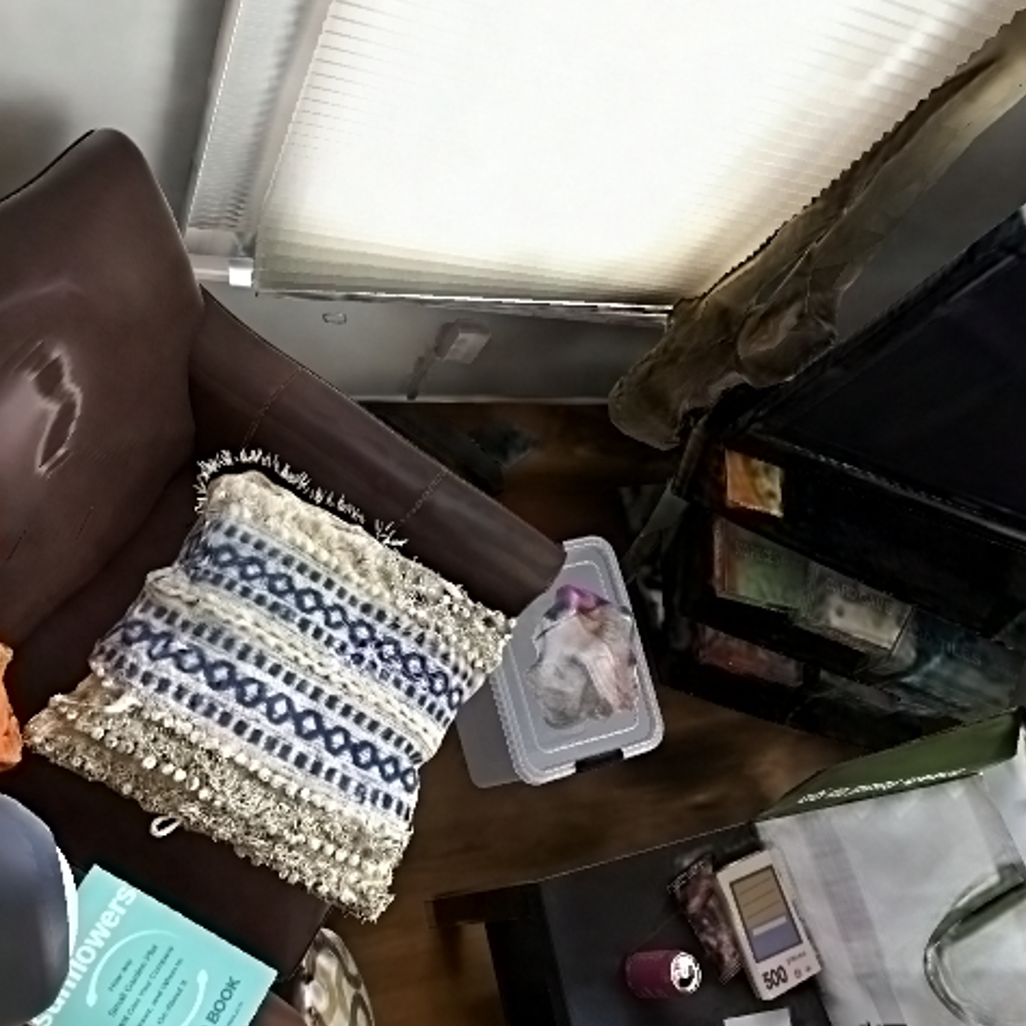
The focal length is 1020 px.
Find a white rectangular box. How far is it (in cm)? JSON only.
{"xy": [756, 927], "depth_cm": 164.8}
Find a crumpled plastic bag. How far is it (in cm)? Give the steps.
Location: (570, 659)
Edge pixels: (575, 586), (582, 718)
Size in the image = √((582 - 575)² + (718 - 586)²) = 132 px
Physical size ≈ 25.4 cm
Distance = focal length · physical size / size in the image = 1020 · 25.4 / 132 = 196.3 cm
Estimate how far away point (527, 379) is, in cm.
241.6
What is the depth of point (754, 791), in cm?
237.0
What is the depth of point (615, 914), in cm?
160.7
